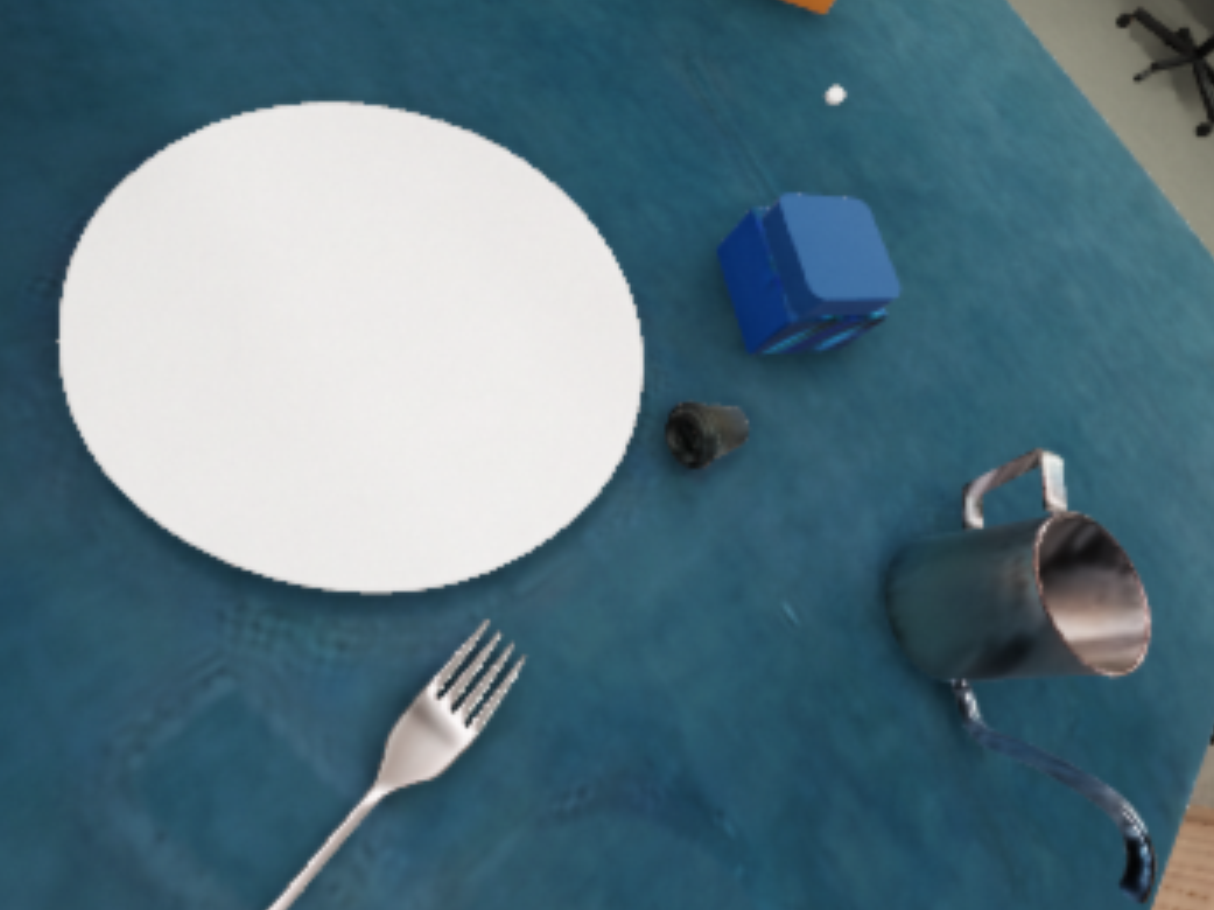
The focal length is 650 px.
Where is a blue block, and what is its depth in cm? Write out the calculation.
Position in the image: (802, 288)
Edge pixels: (731, 298), (884, 247)
Span in the image = √((884 - 731)² + (298 - 247)²) = 161 px
Physical span ≈ 8.1 cm
Distance = focal length · physical span / span in the image = 650 · 8.1 / 161 = 32.7 cm
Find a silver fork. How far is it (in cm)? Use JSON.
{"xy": [414, 736], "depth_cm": 20.9}
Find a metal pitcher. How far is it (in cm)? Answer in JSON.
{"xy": [946, 593], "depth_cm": 28.5}
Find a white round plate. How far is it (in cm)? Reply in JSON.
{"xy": [330, 320], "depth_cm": 26.0}
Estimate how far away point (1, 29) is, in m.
0.253
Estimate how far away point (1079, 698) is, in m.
0.345
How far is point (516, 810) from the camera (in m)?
0.225
